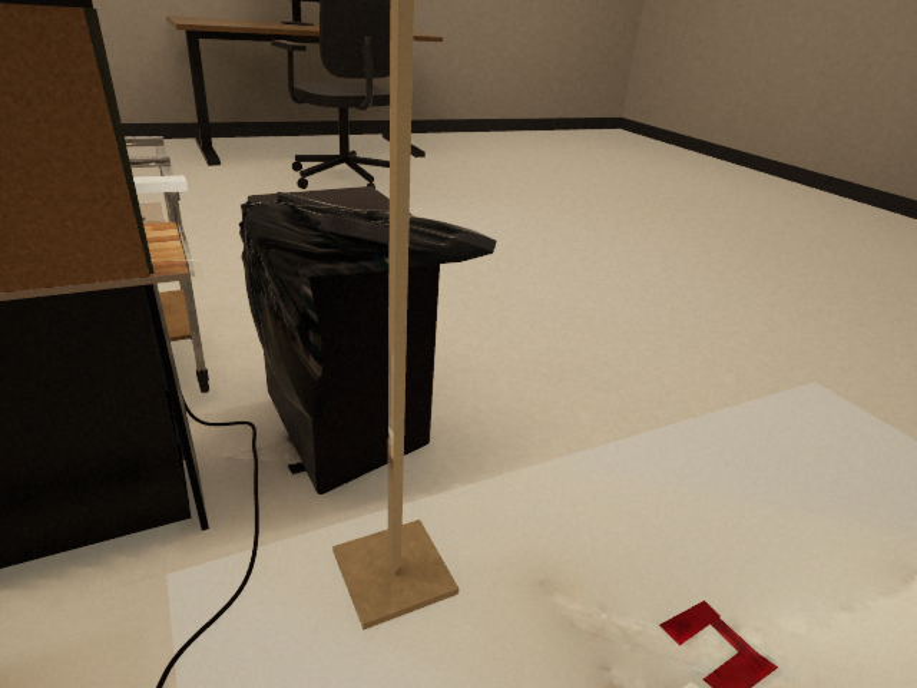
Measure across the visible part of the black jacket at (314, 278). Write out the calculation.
Actual span ≈ 39.4 cm
Opposite edges: (314, 200), (314, 409)
Apparent span = 409 - 200 = 209 px
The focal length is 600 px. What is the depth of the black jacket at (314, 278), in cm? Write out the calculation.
Depth = focal length × actual span / apparent span = 600 × 39.4 / 209 = 113.1 cm
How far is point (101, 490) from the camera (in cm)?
103.9
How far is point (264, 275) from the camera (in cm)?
112.6
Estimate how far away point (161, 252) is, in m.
0.987
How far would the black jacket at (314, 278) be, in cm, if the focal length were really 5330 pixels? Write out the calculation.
Depth = focal length × actual span / apparent span = 5330 × 39.4 / 209 = 1004.8 cm
